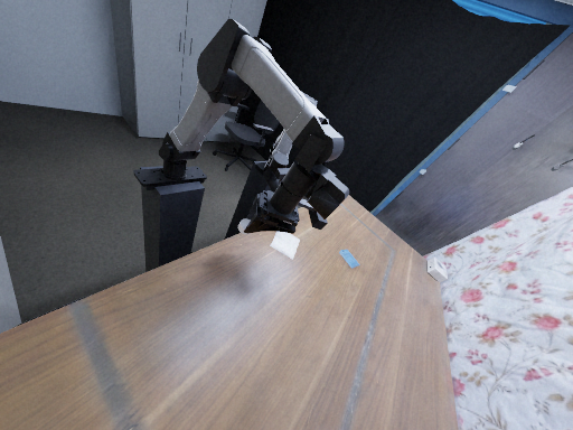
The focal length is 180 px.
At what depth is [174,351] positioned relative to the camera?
30.6 centimetres

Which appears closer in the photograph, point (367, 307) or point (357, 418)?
point (357, 418)

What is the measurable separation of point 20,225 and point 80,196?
32.6 cm

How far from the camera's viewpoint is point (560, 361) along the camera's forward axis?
0.410 metres

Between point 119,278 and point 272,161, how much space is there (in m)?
1.181

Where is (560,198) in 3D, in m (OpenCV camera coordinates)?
(1.192, -0.071, 0.764)

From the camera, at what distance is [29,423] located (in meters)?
0.209

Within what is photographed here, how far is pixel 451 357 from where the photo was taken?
1.942 feet

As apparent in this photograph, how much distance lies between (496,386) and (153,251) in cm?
117.9

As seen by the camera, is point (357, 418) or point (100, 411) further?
point (357, 418)

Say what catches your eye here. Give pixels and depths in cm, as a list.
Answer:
- white tissue [281,240]: 61.1 cm
- white box [439,274]: 90.3 cm

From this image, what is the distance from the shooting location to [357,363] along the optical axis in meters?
0.433

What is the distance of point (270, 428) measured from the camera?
0.960ft

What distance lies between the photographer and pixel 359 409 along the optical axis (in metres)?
0.368

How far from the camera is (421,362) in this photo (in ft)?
1.704

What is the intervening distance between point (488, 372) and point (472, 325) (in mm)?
180

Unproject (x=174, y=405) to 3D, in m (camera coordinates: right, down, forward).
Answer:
(-0.170, 0.288, 0.265)

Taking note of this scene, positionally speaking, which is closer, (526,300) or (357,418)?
(357,418)
